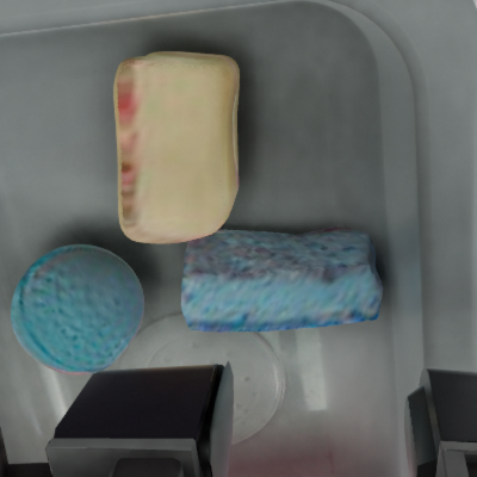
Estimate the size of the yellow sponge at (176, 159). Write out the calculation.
True size ≈ 5.4 cm
Edges: (176, 51), (176, 242)
Size in pixels = 242 − 51 = 191 px
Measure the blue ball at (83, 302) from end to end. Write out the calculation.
True size ≈ 4.0 cm
Edges: (31, 355), (125, 261)
Size in pixels = √((125 − 31)² + (355 − 261)²) = 133 px
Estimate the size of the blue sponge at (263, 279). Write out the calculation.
True size ≈ 6.3 cm
Edges: (182, 281), (379, 277)
Size in pixels = √((379 − 182)² + (281 − 277)²) = 197 px
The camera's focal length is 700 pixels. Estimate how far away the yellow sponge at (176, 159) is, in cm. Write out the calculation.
Distance from the camera = focal length × true size / size in pixels = 700 × 5.4 / 191 = 19.8 cm
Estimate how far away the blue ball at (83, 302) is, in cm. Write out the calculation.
Distance from the camera = focal length × true size / size in pixels = 700 × 4.0 / 133 = 21.1 cm
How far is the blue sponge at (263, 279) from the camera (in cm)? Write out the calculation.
Distance from the camera = focal length × true size / size in pixels = 700 × 6.3 / 197 = 22.4 cm
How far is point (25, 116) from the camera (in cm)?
22.2
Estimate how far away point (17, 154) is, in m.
0.228
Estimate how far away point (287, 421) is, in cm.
27.3
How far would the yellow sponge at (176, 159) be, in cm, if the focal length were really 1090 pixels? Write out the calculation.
Distance from the camera = focal length × true size / size in pixels = 1090 × 5.4 / 191 = 30.8 cm
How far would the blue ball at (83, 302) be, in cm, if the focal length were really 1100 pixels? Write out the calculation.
Distance from the camera = focal length × true size / size in pixels = 1100 × 4.0 / 133 = 33.1 cm
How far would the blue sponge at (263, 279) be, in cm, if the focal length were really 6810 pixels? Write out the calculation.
Distance from the camera = focal length × true size / size in pixels = 6810 × 6.3 / 197 = 217.8 cm
